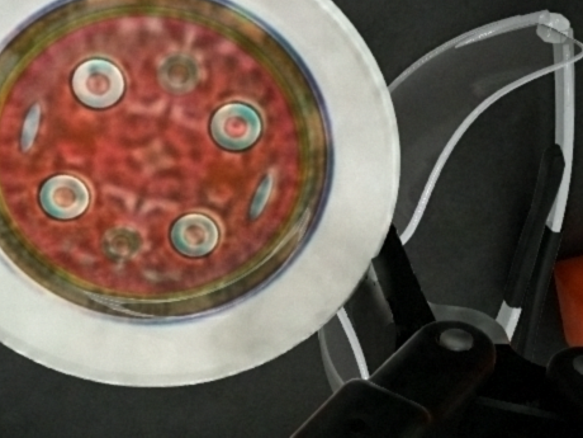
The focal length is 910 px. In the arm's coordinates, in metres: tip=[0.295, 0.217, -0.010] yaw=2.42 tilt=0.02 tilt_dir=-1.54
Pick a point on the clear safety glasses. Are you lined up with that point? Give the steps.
Clear safety glasses: pixel (496, 64)
Going straight down, the gripper lands at: (170, 121)
Error right in the picture ≈ 0.080 m
Error up in the picture ≈ 0.025 m
Picture right, in the arm's axes = (cos(yaw), sin(yaw)) = (cos(2.42), sin(2.42)) = (-0.751, 0.661)
Picture up, in the arm's axes = (-sin(yaw), cos(yaw)) = (-0.661, -0.751)
Move = error right × picture right + error up × picture up = 0.080 × (-0.751, 0.661) + 0.025 × (-0.661, -0.751) = (-0.077, 0.034) m
New position = tip + move = (0.295, 0.217) + (-0.077, 0.034) = (0.218, 0.251) m
Length of the move = √((-0.077)² + 0.034²) = 0.084 m
Lined up (within 0.02 m)? 0.084 ≥ 0.02, so no
